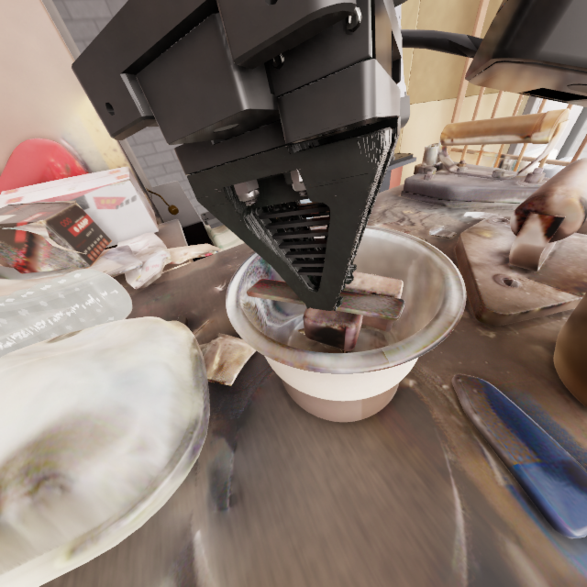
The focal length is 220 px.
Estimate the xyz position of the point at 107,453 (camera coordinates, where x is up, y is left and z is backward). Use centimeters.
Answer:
(-7.2, 8.4, -9.7)

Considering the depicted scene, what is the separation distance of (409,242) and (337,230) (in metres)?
0.10

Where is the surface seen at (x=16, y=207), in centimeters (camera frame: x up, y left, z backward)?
(13.9, 44.8, -35.0)

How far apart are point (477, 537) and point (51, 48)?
2.706ft

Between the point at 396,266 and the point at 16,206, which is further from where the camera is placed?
the point at 16,206

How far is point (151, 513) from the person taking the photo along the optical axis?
0.342ft

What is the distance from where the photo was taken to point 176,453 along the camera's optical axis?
11.6cm

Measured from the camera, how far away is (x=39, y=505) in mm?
87

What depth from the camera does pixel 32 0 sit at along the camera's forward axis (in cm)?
35.8

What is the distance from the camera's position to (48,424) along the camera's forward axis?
9.6 centimetres

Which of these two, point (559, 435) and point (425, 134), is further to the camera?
point (425, 134)

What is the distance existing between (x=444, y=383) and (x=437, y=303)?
0.314ft

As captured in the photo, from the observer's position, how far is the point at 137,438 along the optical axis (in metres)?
0.10

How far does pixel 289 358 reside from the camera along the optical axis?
0.307 ft

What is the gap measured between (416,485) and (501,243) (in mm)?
287

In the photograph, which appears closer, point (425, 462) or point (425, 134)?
point (425, 462)

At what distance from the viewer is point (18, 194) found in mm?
404
